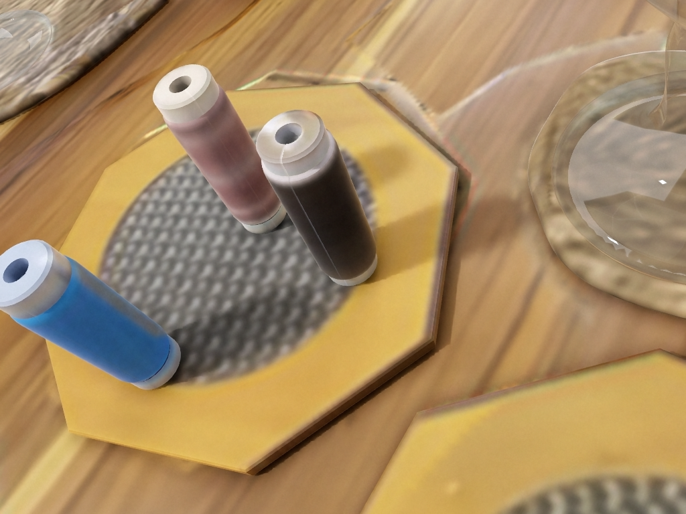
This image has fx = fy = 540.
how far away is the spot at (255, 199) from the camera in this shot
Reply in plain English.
In this image, the depth of the spot at (255, 199) is roughly 155 mm.
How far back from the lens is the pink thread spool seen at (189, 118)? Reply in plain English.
Relative to the camera, the pink thread spool seen at (189, 118) sits at a depth of 129 mm.
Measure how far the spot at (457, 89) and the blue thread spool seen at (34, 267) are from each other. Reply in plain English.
A straight line from the spot at (457, 89) to the blue thread spool seen at (34, 267) would be 143 mm long.
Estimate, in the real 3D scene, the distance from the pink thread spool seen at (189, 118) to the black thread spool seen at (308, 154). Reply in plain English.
The direct distance between the pink thread spool seen at (189, 118) and the black thread spool seen at (308, 154) works out to 39 mm.
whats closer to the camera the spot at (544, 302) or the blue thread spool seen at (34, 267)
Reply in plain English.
Comparing how far the spot at (544, 302) and the blue thread spool seen at (34, 267) are from the camera, the nearer is the blue thread spool seen at (34, 267).
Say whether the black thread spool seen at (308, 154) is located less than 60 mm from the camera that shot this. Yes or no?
No.
